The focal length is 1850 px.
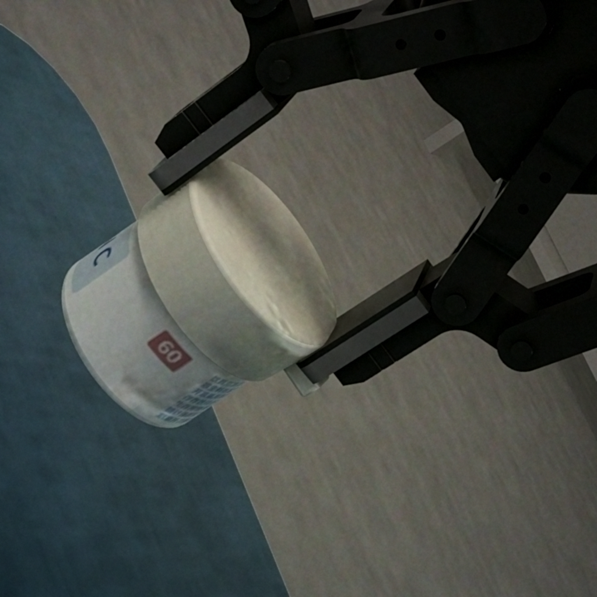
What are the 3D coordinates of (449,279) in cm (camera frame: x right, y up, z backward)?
(3.5, 0.4, -43.2)

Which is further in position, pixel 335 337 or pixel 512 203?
pixel 335 337

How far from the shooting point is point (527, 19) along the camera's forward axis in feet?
1.30

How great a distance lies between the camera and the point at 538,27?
1.305ft

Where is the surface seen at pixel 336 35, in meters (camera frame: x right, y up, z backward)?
(0.009, 0.059, -0.417)

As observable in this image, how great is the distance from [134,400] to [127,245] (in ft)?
0.12

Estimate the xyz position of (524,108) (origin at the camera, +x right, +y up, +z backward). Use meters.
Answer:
(0.051, 0.043, -0.414)

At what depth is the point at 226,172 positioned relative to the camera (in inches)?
17.97

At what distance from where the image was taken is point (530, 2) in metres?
0.40

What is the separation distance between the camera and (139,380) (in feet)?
1.46

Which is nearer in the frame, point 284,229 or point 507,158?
point 507,158

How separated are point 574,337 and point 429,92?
67mm

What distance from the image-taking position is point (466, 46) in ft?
1.33

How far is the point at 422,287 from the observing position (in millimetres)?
440

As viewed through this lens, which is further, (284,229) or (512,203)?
(284,229)

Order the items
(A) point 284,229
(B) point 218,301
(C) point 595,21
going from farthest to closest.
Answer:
(A) point 284,229 → (B) point 218,301 → (C) point 595,21

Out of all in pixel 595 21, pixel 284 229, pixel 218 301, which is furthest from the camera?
pixel 284 229

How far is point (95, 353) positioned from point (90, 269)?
0.02 metres

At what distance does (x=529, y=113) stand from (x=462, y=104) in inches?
0.59

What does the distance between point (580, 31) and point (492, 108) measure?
1.04 inches

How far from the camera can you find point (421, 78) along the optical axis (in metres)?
0.42

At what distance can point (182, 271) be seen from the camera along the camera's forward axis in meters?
0.43

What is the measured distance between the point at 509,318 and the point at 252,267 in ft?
0.20
